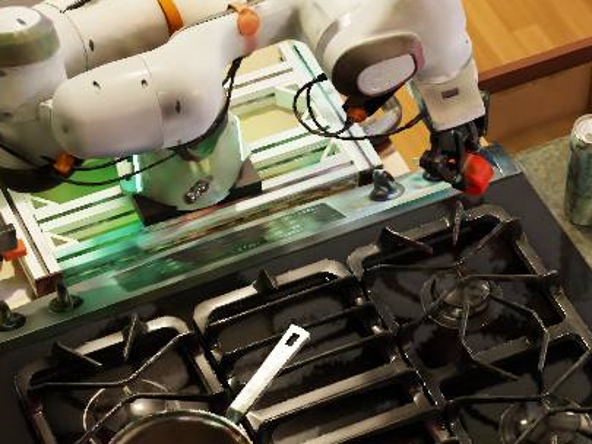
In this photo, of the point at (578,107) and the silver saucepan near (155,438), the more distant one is the point at (578,107).
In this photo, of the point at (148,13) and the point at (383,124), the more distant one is the point at (383,124).
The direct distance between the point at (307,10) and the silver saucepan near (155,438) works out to 53 cm.
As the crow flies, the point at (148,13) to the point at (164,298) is 38 cm.
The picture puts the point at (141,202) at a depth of 310 cm.
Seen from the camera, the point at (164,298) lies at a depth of 293 cm.
